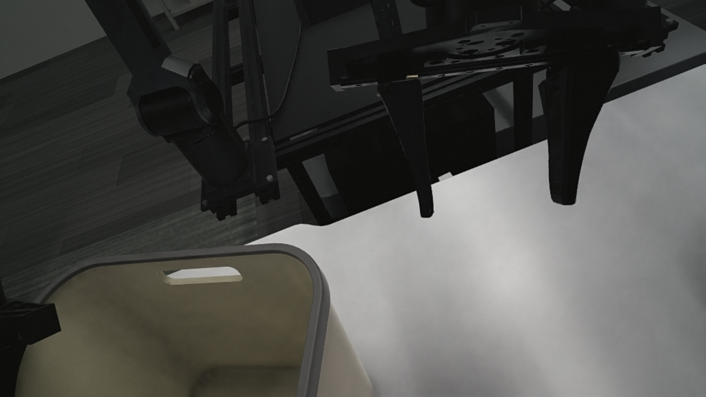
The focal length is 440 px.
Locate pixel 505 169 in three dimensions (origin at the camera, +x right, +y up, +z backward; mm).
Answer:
(200, 37, -573)

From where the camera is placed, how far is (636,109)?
1.889 ft

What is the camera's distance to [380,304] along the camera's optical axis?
49.9cm

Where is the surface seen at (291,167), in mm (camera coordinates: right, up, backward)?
(-131, 67, -931)

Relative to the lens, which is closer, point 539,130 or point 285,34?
point 285,34

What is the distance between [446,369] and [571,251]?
0.19 metres

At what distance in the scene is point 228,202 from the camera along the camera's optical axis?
655 mm

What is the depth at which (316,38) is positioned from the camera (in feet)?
3.14

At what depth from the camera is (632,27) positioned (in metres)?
0.21

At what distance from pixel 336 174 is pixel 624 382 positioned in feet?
2.35

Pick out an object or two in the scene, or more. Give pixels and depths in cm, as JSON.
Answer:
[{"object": "black cable", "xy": [251, 120], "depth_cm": 75.0}]

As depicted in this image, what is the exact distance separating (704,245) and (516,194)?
190 millimetres

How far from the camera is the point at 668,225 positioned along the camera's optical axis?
46.2 centimetres

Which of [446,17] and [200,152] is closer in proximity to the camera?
[446,17]

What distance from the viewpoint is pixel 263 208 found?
1.76 meters

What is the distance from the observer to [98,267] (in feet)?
1.20

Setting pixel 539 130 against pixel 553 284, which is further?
pixel 539 130

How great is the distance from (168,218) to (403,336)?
1.66m
